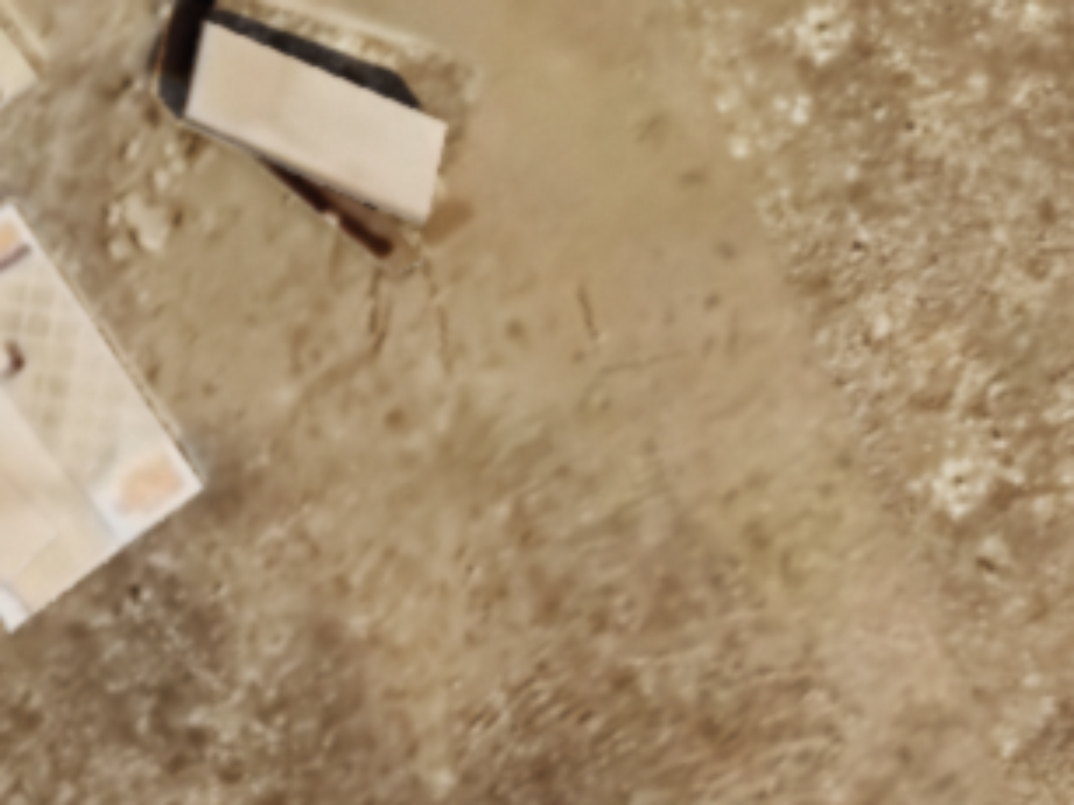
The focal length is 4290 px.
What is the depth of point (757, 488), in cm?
397.9
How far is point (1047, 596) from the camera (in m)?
3.993
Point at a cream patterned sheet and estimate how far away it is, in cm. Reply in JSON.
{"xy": [152, 481], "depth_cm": 393.0}
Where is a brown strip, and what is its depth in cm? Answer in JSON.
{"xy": [379, 243], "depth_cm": 395.7}
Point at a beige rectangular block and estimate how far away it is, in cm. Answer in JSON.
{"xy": [393, 141], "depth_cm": 393.4}
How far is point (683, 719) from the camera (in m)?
3.958
